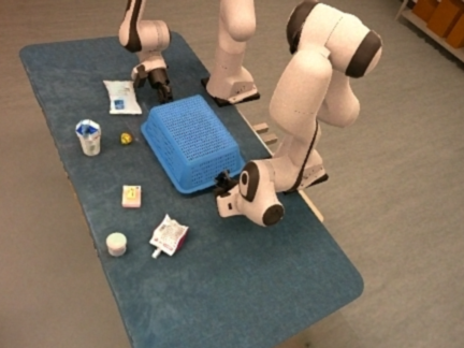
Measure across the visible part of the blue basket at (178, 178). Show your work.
Real span ≈ 25.1 cm
Opposite edges: (160, 162), (222, 124)
Apparent span = sqrt((222 - 160)^2 + (162 - 124)^2) = 73 px
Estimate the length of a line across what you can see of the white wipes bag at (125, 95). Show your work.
Real span ≈ 9.5 cm
Opposite edges: (110, 99), (135, 94)
Apparent span = sqrt((135 - 110)^2 + (99 - 94)^2) = 25 px
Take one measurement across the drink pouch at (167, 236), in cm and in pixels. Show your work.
Real span ≈ 10.1 cm
Opposite edges: (159, 251), (176, 222)
Apparent span = sqrt((176 - 159)^2 + (251 - 222)^2) = 34 px
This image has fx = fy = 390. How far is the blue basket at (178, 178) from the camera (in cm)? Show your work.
Depth = focal length * real span / apparent span = 390 * 25.1 / 73 = 134.1 cm
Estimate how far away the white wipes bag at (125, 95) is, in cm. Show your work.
Depth = focal length * real span / apparent span = 390 * 9.5 / 25 = 148.2 cm
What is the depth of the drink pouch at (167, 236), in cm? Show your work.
Depth = focal length * real span / apparent span = 390 * 10.1 / 34 = 115.9 cm
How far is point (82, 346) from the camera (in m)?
1.64
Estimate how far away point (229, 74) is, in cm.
154.4
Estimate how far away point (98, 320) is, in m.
1.72
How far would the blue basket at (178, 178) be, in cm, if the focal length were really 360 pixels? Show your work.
Depth = focal length * real span / apparent span = 360 * 25.1 / 73 = 123.8 cm
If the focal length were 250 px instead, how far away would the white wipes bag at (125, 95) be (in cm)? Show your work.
Depth = focal length * real span / apparent span = 250 * 9.5 / 25 = 95.0 cm
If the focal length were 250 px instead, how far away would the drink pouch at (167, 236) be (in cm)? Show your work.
Depth = focal length * real span / apparent span = 250 * 10.1 / 34 = 74.3 cm
